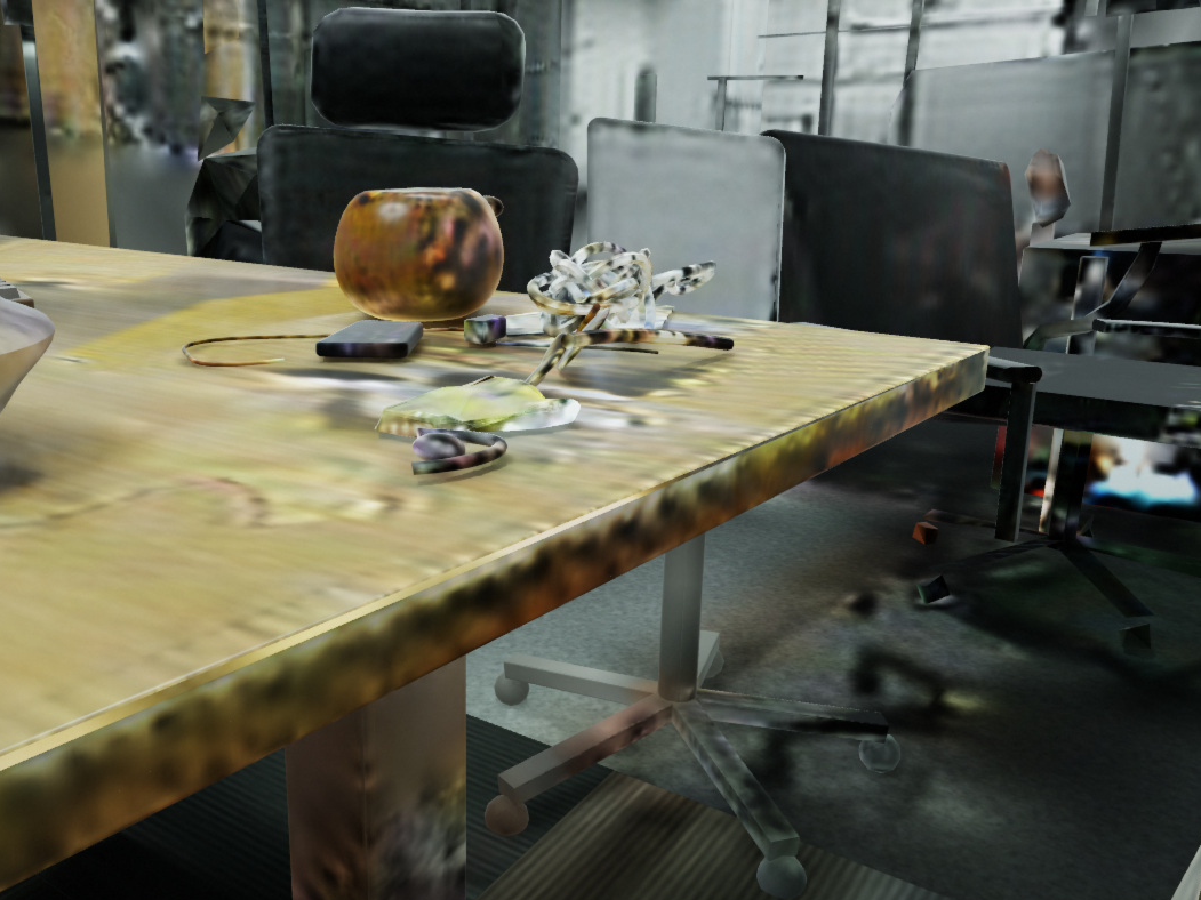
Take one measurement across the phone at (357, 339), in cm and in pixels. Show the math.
Real size: about 5.7 cm
Edges: (323, 339), (420, 339)
Size in the image = 420 - 323 = 97 px
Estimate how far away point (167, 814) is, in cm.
141.2
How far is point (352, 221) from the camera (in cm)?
66.8
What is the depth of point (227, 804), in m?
1.434
